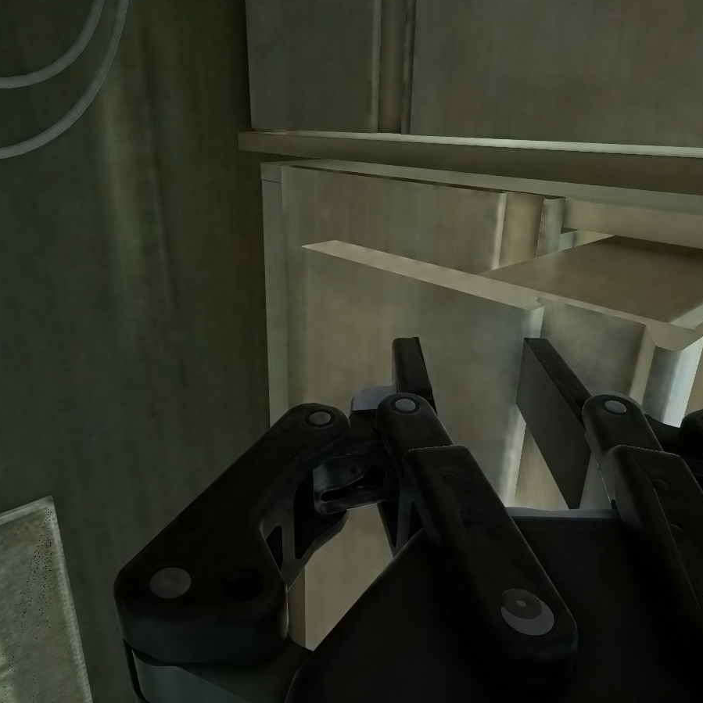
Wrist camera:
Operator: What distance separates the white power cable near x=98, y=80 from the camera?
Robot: 18.9 in.
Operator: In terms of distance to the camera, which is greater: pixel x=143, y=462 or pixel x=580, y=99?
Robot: Pixel x=143, y=462.
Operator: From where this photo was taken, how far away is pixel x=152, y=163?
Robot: 21.5 in.
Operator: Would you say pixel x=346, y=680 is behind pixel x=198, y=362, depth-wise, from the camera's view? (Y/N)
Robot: N.
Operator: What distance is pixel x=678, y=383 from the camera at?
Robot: 5.5 in.
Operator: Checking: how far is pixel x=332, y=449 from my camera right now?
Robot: 4.4 in.
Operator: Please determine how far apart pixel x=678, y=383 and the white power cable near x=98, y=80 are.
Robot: 20.5 in.
